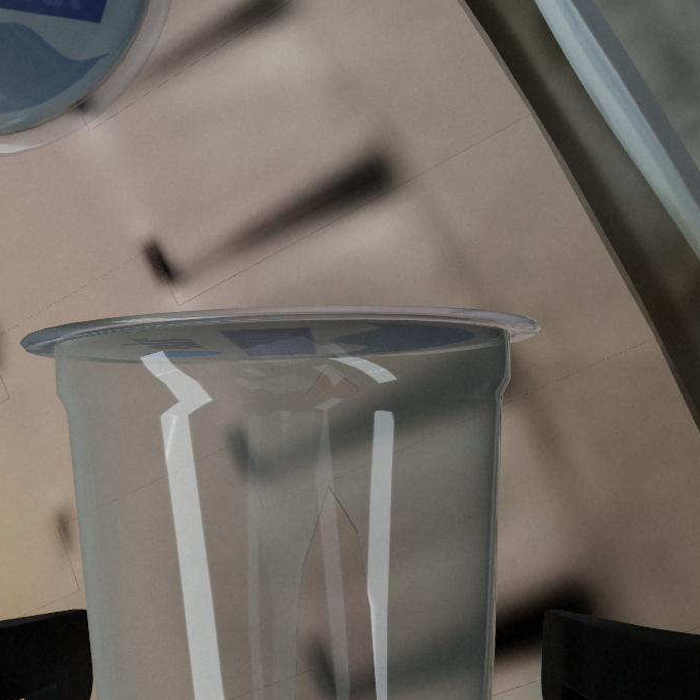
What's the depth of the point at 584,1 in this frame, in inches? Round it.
It's about 5 inches away.

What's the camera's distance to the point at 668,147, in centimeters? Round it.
It's 12 centimeters away.

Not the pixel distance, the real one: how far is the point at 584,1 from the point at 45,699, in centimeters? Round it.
13 centimeters

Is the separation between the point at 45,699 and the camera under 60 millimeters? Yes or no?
no

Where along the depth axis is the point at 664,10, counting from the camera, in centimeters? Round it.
Somewhere near 12 centimeters.

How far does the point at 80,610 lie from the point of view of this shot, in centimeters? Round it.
The depth is 15 centimeters.

